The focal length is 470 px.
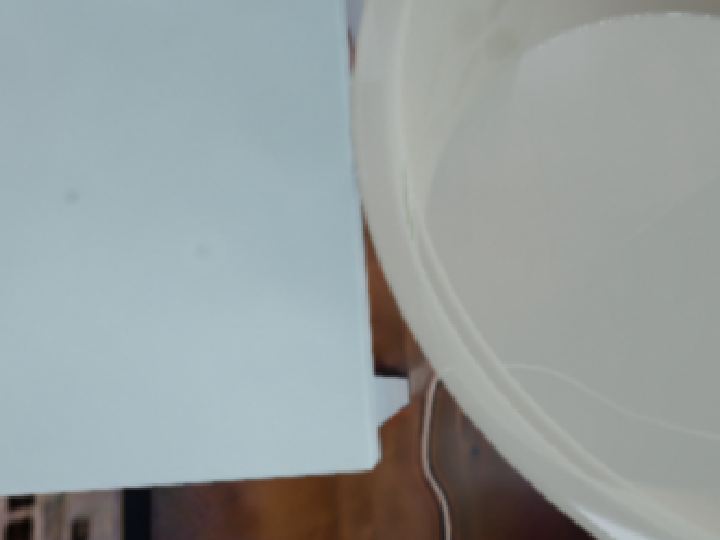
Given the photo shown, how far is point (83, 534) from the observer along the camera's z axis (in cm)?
83.0

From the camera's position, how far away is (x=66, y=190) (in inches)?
11.39

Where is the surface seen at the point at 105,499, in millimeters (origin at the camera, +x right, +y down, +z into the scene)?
(-475, 442, 893)

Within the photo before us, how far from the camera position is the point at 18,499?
2.376 ft

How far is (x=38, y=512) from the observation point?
752 mm

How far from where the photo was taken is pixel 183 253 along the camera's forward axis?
0.879ft

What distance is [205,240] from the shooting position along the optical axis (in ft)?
0.878

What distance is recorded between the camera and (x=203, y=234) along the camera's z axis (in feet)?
0.882

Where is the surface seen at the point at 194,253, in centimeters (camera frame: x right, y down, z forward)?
(-8.8, -0.7, 26.7)

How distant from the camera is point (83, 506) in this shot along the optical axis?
84.1cm

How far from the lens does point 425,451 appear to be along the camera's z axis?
3.041 feet
